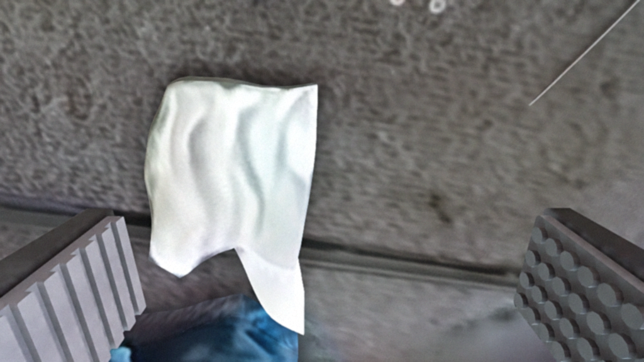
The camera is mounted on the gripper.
### I want to know how far the white rag at (214, 146) is from the camera.
Options: 9cm | 14cm | 30cm | 20cm
14cm

### Quick check: how far is the surface at (136, 337) from the white rag at (214, 146)?
Options: 22cm | 11cm
11cm

### Depth reading at the surface at (296, 149)?
Options: 9cm | 21cm | 14cm
14cm

